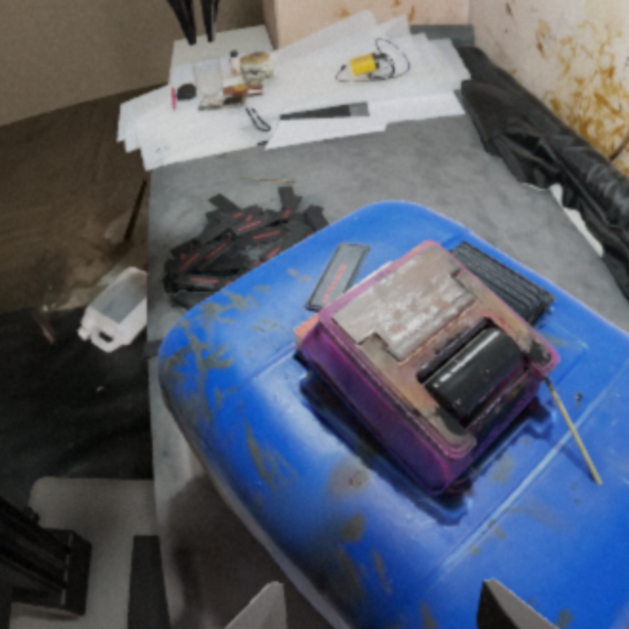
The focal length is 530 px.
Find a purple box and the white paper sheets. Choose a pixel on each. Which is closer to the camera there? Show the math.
Purple box: at (406, 374), depth ≈ 23.2 cm
White paper sheets: at (157, 119), depth ≈ 95.8 cm
Compare the depths: 23.2 < 95.8
Closer to the camera: purple box
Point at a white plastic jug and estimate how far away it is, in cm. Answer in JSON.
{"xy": [121, 304], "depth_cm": 146.2}
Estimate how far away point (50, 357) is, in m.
1.435
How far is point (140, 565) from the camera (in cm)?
85.2
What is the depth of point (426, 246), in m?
0.276
